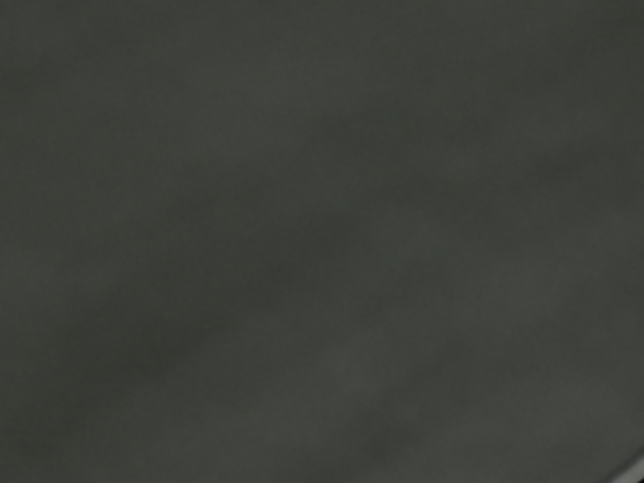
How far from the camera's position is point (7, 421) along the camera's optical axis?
0.822 metres

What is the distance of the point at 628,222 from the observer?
37.80 inches

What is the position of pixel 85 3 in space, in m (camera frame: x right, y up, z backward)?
(-0.118, 0.119, -0.733)

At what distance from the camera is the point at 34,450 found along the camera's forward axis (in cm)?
83.9

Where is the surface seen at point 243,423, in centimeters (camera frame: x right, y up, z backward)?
(-5.0, -11.5, -89.6)

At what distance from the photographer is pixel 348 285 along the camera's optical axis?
88.3 cm

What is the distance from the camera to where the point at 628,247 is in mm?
971

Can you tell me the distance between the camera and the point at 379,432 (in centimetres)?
94.9

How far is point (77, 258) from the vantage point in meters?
0.795

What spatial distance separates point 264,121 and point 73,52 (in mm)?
118

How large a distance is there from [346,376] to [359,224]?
0.109 meters

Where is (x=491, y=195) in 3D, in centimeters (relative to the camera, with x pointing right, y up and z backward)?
(10.7, 2.9, -89.9)

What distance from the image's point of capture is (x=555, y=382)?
1.000m

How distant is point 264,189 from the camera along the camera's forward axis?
0.826 meters
